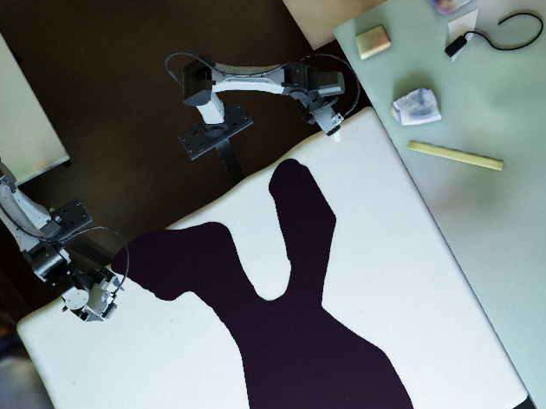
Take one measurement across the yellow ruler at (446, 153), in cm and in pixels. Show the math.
True span ≈ 27.5 cm
Endpoints: (408, 144), (502, 166)
Apparent span = sqrt((502 - 408)^2 + (166 - 144)^2) = 97 px
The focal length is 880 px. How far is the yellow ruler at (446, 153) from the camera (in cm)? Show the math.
Depth = focal length * true span / apparent span = 880 * 27.5 / 97 = 249.5 cm
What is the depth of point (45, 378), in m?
2.42
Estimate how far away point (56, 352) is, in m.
2.44
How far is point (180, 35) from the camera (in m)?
3.63
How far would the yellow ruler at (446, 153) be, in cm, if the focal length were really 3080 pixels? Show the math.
Depth = focal length * true span / apparent span = 3080 * 27.5 / 97 = 873.2 cm
